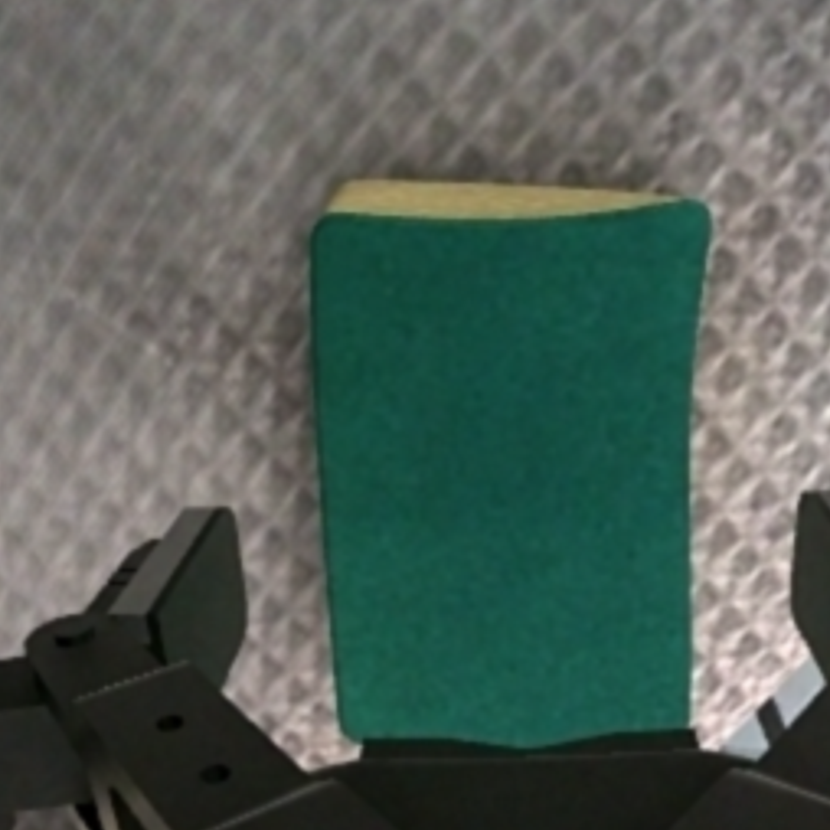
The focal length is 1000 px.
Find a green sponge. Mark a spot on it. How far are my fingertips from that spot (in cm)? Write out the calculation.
Where the fingertips would meet: at (517, 543), depth ≈ 15.5 cm
Green sponge: at (501, 540), depth ≈ 16.2 cm
Ahead = object depth - fingertip depth = 16.2 - 15.5 = 0.7 cm
Right of the fingertips ≈ -0.2 cm
Down from the fingertips ≈ 0.0 cm
Distance = sqrt(ahead^2 + right^2 + down^2) = sqrt(0.7^2 + (-0.2)^2 + 0.0^2) = 0.7 cm
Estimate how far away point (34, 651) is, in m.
0.10
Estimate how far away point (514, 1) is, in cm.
16.2
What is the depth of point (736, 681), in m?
0.20
